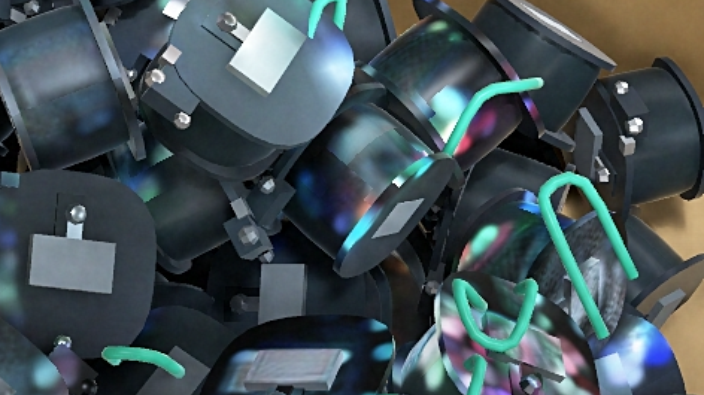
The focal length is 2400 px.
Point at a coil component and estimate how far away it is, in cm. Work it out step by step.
Position in the image: (225, 73)
Edge pixels: (174, 23), (330, 119)
Span in pixels = sqrt((330 - 174)^2 + (119 - 23)^2) = 183 px
Real span ≈ 3.5 cm
Distance from the camera = focal length * real span / span in pixels = 2400 * 3.5 / 183 = 45.9 cm
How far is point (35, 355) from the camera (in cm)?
43.7
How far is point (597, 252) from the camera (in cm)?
48.0
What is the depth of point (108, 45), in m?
0.447
